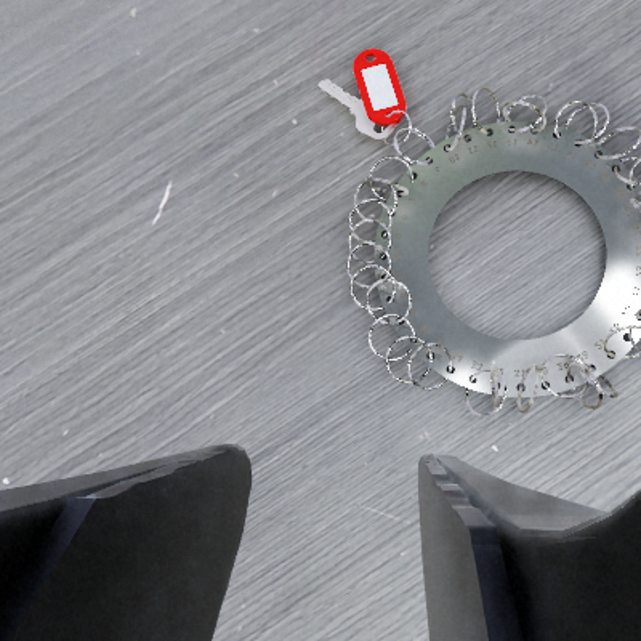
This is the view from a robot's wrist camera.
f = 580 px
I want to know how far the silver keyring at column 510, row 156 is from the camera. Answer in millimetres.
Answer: 284
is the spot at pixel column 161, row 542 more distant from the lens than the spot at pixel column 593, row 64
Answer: No
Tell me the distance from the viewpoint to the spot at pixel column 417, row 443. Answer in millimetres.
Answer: 272
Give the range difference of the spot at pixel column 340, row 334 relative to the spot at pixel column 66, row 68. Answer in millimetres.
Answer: -66
